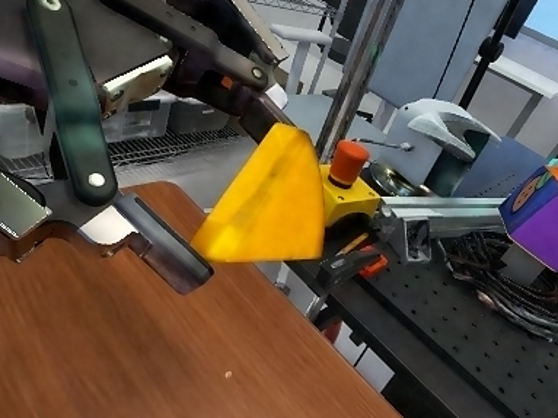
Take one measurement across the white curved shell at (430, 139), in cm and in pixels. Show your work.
True size ≈ 12.7 cm
Endpoints: (397, 113), (468, 170)
Apparent size = √((468 − 397)² + (170 − 113)²) = 91 px
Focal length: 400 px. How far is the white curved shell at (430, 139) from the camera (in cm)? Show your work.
Distance from the camera = focal length × true size / apparent size = 400 × 12.7 / 91 = 55.8 cm
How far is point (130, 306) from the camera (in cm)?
24.7
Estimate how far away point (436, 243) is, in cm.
51.0
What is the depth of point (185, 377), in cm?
22.5
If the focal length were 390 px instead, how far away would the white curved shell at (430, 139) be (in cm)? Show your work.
Distance from the camera = focal length × true size / apparent size = 390 × 12.7 / 91 = 54.4 cm
